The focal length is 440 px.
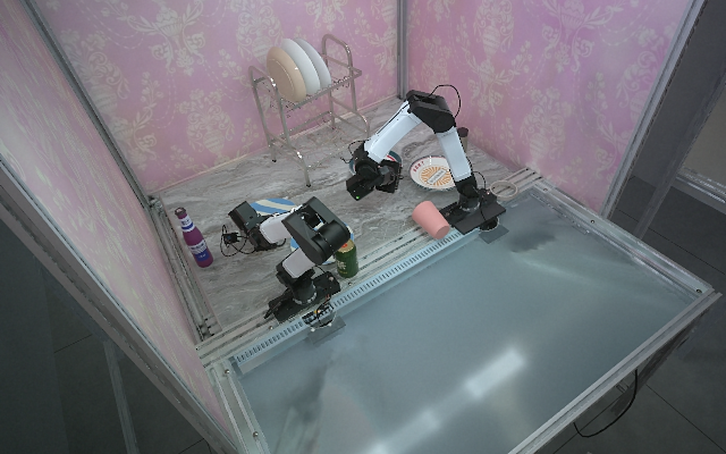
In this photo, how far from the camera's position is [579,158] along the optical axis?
1383mm

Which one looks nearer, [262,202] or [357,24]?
[262,202]

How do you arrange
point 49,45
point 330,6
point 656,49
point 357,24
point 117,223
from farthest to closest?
1. point 357,24
2. point 330,6
3. point 49,45
4. point 656,49
5. point 117,223

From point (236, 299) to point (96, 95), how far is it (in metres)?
0.78

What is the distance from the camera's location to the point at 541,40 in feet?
4.31

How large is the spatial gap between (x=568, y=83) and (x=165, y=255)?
139.2 cm

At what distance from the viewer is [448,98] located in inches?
70.71

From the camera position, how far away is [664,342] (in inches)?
42.46

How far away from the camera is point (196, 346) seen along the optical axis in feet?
3.83

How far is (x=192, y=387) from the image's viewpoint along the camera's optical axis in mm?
848

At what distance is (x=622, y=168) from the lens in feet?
4.15

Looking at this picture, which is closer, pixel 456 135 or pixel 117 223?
pixel 117 223

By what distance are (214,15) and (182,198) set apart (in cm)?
63.9

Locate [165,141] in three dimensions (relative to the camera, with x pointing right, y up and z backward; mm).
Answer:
(-712, 308, -1572)

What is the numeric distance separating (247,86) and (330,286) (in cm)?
87.0

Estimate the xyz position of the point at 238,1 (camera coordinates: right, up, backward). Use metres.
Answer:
(-0.409, 0.742, -1.439)

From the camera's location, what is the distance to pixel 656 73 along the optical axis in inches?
42.52
